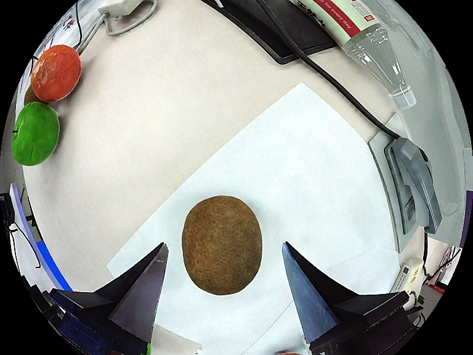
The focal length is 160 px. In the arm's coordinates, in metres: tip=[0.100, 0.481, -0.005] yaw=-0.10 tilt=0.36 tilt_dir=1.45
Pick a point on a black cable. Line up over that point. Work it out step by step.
Black cable: pixel (342, 88)
Going straight down, the gripper lands at: (226, 236)
Gap right in the picture ≈ 0.117 m
Gap up in the picture ≈ 0.133 m
Picture right, in the arm's axes = (cos(yaw), sin(yaw)) = (cos(-0.10), sin(-0.10)) = (0.995, -0.100)
Picture up, in the arm's axes = (-sin(yaw), cos(yaw)) = (0.100, 0.995)
Move = gap right × picture right + gap up × picture up = 0.117 × (0.995, -0.100) + 0.133 × (0.100, 0.995) = (0.130, 0.121) m
Goal = tip + move = (0.100, 0.481) + (0.130, 0.121) = (0.230, 0.602) m
Distance to move = √(0.130² + 0.121²) = 0.178 m
Lined up already (within 0.02 m)? 0.178 ≥ 0.02, so no
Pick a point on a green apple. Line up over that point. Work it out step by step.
Green apple: pixel (57, 130)
Going straight down, the gripper lands at: (226, 236)
Gap right in the picture ≈ -0.215 m
Gap up in the picture ≈ 0.116 m
Picture right, in the arm's axes = (cos(yaw), sin(yaw)) = (cos(-0.10), sin(-0.10)) = (0.995, -0.100)
Picture up, in the arm's axes = (-sin(yaw), cos(yaw)) = (0.100, 0.995)
Move = gap right × picture right + gap up × picture up = -0.215 × (0.995, -0.100) + 0.116 × (0.100, 0.995) = (-0.202, 0.137) m
Goal = tip + move = (0.100, 0.481) + (-0.202, 0.137) = (-0.102, 0.618) m
Distance to move = √((-0.202)² + 0.137²) = 0.244 m
Lined up already (within 0.02 m)? 0.244 ≥ 0.02, so no
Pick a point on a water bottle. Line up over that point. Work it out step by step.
Water bottle: pixel (345, 27)
Going straight down, the gripper lands at: (226, 236)
Gap right in the picture ≈ 0.121 m
Gap up in the picture ≈ 0.193 m
Picture right, in the arm's axes = (cos(yaw), sin(yaw)) = (cos(-0.10), sin(-0.10)) = (0.995, -0.100)
Picture up, in the arm's axes = (-sin(yaw), cos(yaw)) = (0.100, 0.995)
Move = gap right × picture right + gap up × picture up = 0.121 × (0.995, -0.100) + 0.193 × (0.100, 0.995) = (0.140, 0.180) m
Goal = tip + move = (0.100, 0.481) + (0.140, 0.180) = (0.240, 0.661) m
Distance to move = √(0.140² + 0.180²) = 0.228 m
Lined up already (within 0.02 m)? 0.228 ≥ 0.02, so no
